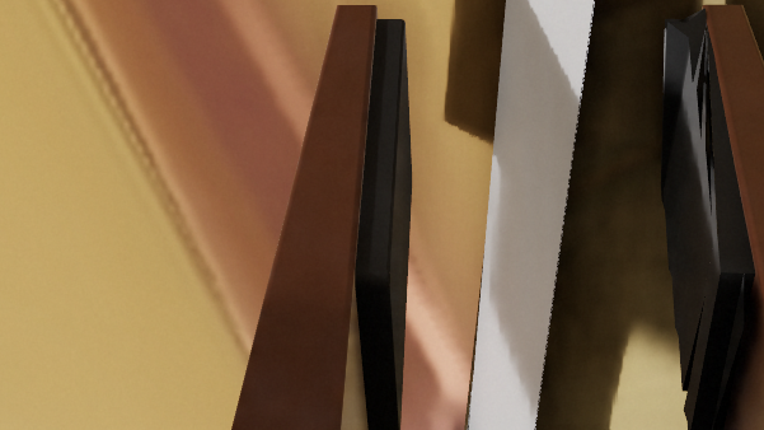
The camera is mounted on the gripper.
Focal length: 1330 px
**How far across, left or right, is point 492,166 from the jaws?**
Left: 5 mm

**From this vantage point, how far off is point 492,166?**
170 mm

